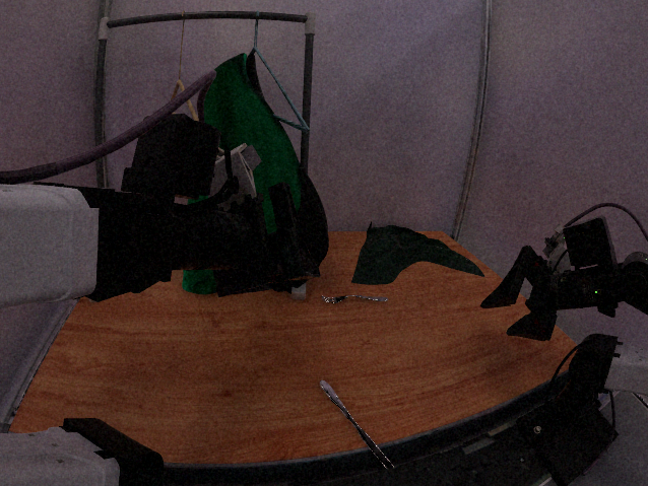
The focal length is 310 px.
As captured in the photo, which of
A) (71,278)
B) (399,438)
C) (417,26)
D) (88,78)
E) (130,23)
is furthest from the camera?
(417,26)

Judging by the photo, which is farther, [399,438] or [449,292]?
[449,292]

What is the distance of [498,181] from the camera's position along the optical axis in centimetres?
90.1

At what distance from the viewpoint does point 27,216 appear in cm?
8.3

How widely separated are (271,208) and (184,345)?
29.4cm

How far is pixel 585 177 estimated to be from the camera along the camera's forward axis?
57.5 cm

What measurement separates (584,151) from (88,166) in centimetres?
130.5

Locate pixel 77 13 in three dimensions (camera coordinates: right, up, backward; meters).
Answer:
(-0.574, 0.550, -0.410)

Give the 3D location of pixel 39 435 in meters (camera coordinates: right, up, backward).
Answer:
(-0.181, -0.129, -0.108)

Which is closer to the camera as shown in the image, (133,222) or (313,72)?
(133,222)

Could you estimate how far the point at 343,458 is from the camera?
0.337 meters

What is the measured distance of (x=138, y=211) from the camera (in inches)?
5.89

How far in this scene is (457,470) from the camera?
305 mm

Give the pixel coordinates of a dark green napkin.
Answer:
[374, 258]

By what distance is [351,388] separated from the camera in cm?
44.1

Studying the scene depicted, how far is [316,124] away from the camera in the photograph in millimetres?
832

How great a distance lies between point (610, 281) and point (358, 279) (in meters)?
0.549

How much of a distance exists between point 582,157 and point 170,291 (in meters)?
1.053
